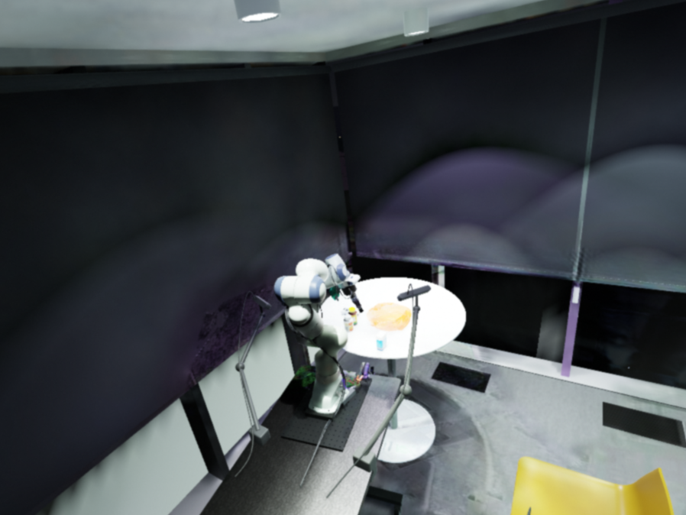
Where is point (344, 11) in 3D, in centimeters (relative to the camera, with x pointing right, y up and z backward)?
(0.5, 107.0, -168.8)

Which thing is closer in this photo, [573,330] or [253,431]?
[253,431]

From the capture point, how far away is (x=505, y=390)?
3021mm

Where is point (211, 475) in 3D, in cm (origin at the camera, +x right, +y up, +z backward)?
(-92.2, -153.4, -258.6)

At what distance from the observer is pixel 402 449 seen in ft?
8.569

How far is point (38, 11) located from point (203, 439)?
2.332 meters

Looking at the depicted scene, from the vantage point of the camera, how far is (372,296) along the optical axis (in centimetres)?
256.8

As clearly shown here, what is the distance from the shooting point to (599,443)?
250.8cm

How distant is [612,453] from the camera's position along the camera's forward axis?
243.4 centimetres

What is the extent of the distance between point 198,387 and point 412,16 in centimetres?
233.8

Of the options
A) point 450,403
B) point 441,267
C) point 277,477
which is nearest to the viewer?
point 277,477

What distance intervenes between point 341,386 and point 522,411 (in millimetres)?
1734

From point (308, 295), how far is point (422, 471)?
1.713 m

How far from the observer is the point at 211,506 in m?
1.434

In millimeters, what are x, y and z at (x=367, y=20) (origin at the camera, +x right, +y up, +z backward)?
(118, 1201, -1966)

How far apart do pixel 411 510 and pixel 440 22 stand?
9.799 feet

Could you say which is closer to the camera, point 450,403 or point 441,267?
point 450,403

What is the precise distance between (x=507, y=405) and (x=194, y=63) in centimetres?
309.1

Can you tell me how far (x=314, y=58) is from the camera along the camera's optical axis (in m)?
2.896

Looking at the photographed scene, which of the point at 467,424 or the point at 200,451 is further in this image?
the point at 467,424

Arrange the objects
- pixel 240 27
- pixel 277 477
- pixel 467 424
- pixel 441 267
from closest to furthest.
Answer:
pixel 277 477
pixel 240 27
pixel 467 424
pixel 441 267

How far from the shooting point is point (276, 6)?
99.6 cm

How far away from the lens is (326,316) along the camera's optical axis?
2.387 meters
